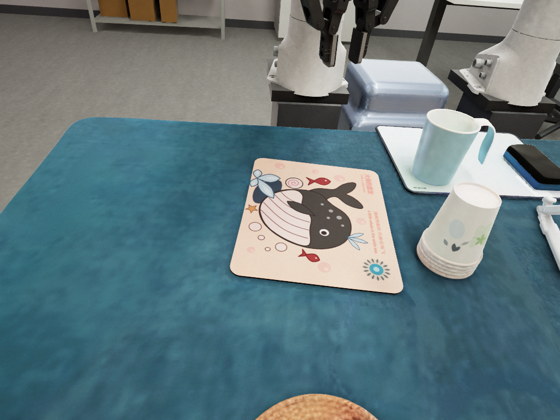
depth of the light blue mug @ (x=447, y=126)
59.2 cm

Am I right that point (x=429, y=201) is closer to the camera than point (x=277, y=227), or not?
No

Estimate how far from the lens point (x=325, y=139) is.
68.8 cm

Tell me how far into the scene the black eraser @ (x=530, y=156) sits, measured from the camera.
63.8 cm

From where this photo was taken, how far away is point (x=307, y=386)?
33.2 cm

For point (x=406, y=129) and point (x=104, y=188), which is farther from the camera?
Point (x=406, y=129)

Could you estimate how far point (x=160, y=179) is from the camera?
55.1 cm

